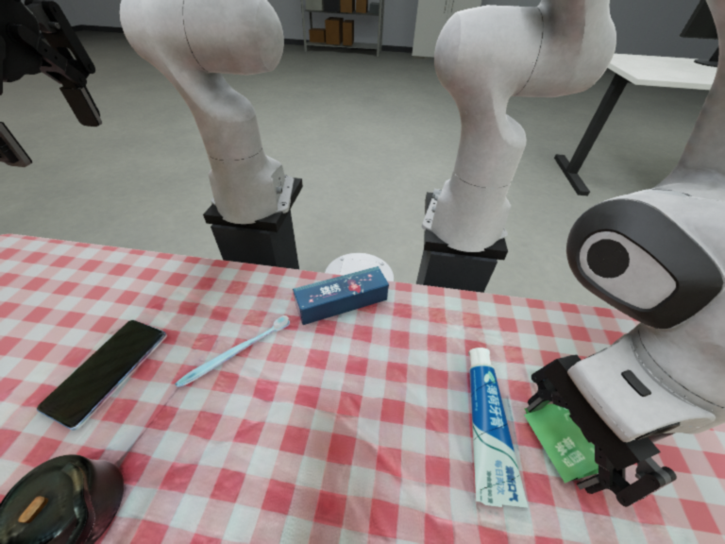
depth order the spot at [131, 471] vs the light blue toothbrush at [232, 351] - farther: the light blue toothbrush at [232, 351]
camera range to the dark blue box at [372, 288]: 21.4 in
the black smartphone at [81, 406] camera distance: 16.7 in
